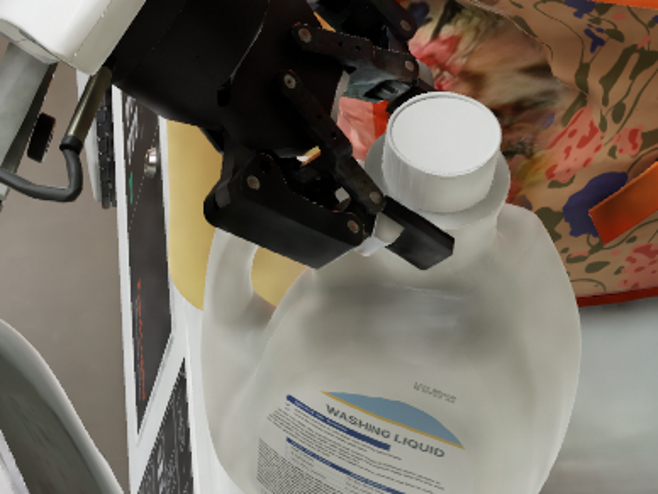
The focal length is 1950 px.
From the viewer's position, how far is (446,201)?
2.608 ft

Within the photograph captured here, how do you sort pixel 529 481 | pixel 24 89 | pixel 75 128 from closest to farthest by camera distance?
pixel 75 128 < pixel 24 89 < pixel 529 481

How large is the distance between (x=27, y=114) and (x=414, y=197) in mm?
161

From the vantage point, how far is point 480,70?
1.040 meters

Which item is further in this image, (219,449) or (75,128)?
(219,449)

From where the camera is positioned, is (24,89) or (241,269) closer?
(24,89)

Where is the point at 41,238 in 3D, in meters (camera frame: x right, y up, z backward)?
(-0.372, 0.011, -2.515)

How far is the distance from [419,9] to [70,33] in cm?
40.2

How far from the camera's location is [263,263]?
1.065m

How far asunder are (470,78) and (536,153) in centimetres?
5.5

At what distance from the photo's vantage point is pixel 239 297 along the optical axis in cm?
95.5

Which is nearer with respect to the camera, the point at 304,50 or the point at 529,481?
the point at 304,50

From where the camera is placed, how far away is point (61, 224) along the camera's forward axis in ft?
8.298

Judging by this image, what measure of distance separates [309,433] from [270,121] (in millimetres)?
205

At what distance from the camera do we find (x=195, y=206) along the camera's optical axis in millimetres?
1035

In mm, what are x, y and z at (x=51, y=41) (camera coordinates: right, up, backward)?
(-96, 71, -675)

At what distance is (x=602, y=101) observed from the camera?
1.038 m

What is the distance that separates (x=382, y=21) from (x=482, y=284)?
0.119 meters

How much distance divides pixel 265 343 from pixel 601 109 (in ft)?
0.760

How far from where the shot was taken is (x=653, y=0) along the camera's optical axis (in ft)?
3.235

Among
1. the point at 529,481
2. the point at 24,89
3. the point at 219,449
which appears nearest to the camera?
the point at 24,89

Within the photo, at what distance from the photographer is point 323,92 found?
2.579ft

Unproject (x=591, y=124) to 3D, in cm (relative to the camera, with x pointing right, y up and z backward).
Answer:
(14.0, 6.5, -105.0)
